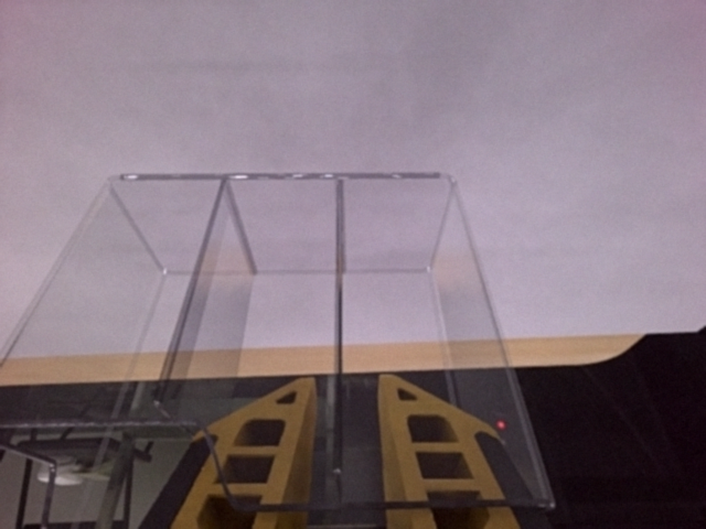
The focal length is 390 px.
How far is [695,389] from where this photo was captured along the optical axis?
3.751ft

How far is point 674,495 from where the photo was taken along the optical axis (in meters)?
1.047

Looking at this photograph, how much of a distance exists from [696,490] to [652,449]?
126 mm

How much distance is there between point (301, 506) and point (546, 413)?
132.1 cm

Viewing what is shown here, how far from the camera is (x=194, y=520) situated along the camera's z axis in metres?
0.072

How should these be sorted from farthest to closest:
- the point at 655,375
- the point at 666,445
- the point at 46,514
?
the point at 655,375
the point at 666,445
the point at 46,514

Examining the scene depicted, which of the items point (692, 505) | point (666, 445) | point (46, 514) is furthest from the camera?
point (666, 445)

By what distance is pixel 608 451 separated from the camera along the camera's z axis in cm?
111.8

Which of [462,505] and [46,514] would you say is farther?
[46,514]

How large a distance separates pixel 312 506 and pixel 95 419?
0.165 ft

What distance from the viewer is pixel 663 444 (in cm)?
112.2

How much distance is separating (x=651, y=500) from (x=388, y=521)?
1353 millimetres

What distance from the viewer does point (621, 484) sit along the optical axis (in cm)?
106.8

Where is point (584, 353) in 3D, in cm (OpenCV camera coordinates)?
(18.8, 7.2, 31.4)

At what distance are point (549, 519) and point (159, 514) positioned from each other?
4.116 feet

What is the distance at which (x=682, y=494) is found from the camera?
41.25 inches

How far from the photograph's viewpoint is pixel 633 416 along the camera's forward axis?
1172 millimetres

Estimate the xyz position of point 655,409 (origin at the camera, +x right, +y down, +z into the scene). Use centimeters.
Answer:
(92.5, 44.3, 118.0)

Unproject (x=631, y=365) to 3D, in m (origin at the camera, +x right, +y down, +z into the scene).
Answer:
(0.912, 0.331, 1.265)

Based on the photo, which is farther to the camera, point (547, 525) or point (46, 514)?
point (46, 514)

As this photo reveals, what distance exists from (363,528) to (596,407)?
4.447 ft

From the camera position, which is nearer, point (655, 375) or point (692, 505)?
point (692, 505)

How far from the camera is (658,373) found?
47.67 inches
